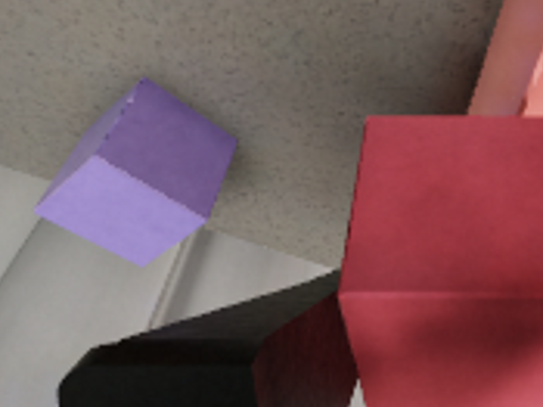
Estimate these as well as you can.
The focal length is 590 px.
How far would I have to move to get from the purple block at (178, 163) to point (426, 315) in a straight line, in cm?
20.2cm
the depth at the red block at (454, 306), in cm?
11.5cm
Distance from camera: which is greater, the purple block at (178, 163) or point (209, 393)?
the purple block at (178, 163)
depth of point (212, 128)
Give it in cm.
32.6cm
